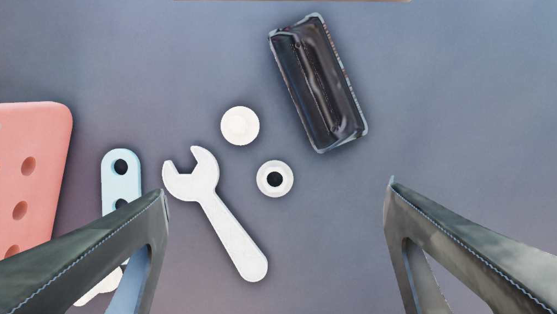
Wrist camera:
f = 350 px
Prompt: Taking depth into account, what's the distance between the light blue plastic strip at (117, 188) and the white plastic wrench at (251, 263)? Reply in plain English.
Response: 134 mm or so.

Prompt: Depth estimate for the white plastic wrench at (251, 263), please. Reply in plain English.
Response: Roughly 310 mm.

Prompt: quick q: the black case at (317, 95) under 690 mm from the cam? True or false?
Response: True.

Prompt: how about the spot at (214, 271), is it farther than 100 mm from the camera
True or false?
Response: True.

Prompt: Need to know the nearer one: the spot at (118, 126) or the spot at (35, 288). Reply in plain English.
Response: The spot at (35, 288), I think.

